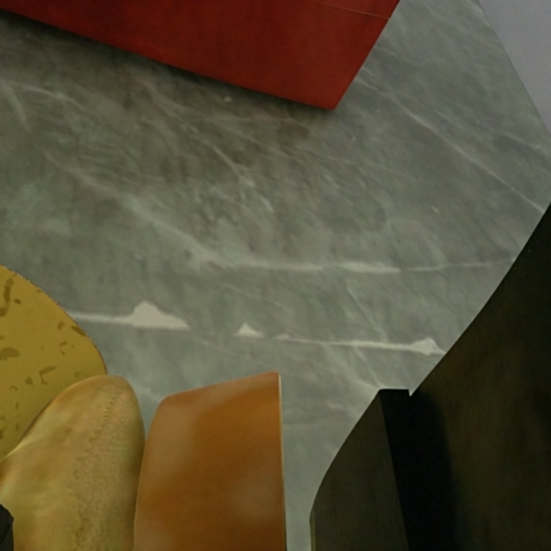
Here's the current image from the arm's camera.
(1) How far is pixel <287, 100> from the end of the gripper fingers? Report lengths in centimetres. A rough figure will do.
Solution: Roughly 27 cm
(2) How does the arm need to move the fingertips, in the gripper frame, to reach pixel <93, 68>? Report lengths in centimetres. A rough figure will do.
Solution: 6 cm to the left, 9 cm up, 22 cm forward
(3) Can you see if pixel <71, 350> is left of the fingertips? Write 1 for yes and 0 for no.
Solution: 1
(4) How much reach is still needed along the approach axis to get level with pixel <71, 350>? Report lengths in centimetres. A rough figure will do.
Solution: Roughly 8 cm
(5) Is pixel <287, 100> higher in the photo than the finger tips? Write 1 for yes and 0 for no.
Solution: 1
